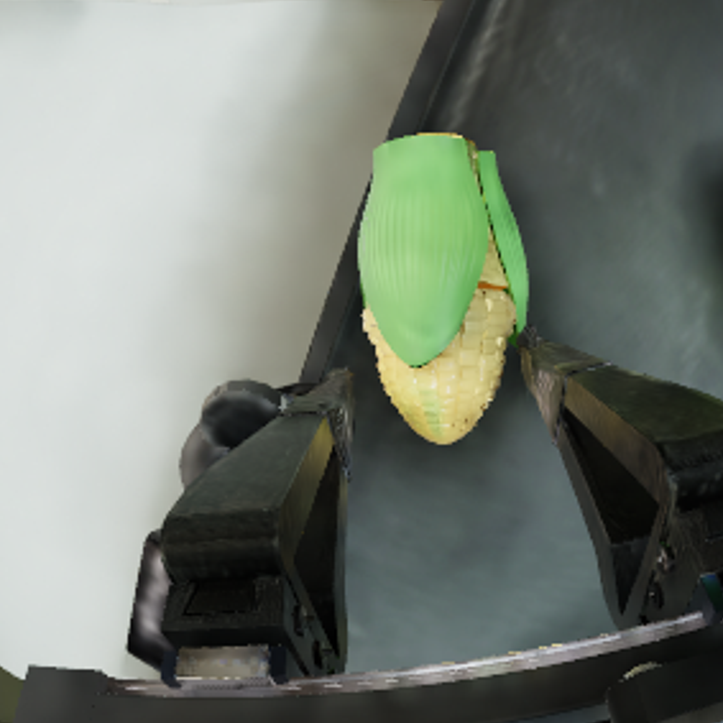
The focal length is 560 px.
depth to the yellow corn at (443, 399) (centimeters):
13.6
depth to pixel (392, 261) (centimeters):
12.9
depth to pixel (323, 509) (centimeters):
12.1
